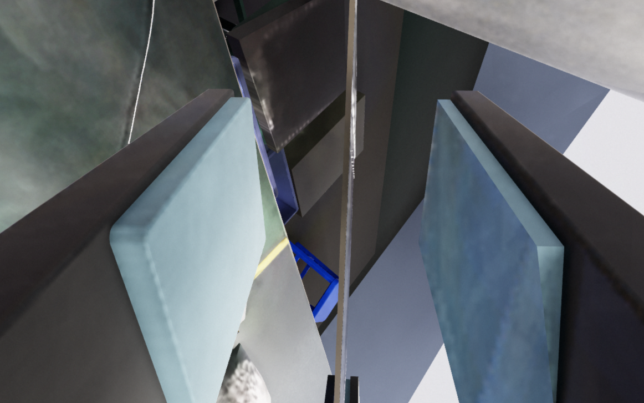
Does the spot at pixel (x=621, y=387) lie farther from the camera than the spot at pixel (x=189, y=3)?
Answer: No
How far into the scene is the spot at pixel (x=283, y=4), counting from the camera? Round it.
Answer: 0.69 meters
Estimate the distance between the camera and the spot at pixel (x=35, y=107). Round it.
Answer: 0.21 meters
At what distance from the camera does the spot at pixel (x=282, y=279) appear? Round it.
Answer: 0.64 meters
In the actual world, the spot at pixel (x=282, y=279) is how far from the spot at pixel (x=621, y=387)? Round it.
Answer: 0.63 meters
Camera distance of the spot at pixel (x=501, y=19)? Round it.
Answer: 0.20 meters
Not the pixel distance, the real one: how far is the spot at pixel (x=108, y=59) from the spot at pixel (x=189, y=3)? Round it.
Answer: 0.06 meters
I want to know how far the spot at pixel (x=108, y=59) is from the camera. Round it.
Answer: 0.23 meters
